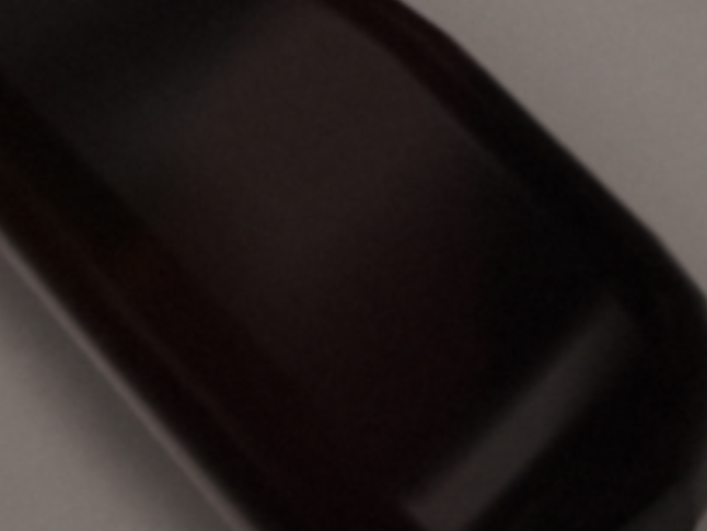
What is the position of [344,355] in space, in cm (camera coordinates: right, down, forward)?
(-0.1, 0.7, 15.3)

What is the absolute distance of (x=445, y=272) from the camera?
0.155 m

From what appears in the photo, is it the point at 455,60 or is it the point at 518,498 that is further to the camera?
the point at 455,60

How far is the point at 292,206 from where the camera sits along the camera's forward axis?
0.529 ft

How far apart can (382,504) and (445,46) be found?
1.72 inches

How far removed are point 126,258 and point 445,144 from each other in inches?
1.09

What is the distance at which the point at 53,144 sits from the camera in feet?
0.559

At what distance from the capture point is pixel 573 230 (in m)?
0.156

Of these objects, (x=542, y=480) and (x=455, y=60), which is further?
(x=455, y=60)

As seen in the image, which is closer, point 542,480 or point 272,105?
point 542,480

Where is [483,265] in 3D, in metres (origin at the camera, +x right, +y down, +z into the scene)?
(0.010, 0.000, 0.155)

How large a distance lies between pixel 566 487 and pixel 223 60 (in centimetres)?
5.1

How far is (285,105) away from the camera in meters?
0.167

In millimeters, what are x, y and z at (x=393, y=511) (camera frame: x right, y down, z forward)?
(3, 18, 146)

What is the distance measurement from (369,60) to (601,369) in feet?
0.118

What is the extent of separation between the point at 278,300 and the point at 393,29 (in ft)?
0.093

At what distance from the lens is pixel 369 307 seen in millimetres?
155

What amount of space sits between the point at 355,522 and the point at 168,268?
28mm

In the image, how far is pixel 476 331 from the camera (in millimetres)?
152

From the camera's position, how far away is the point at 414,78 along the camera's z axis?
16.6cm

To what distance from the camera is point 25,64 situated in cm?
17.6
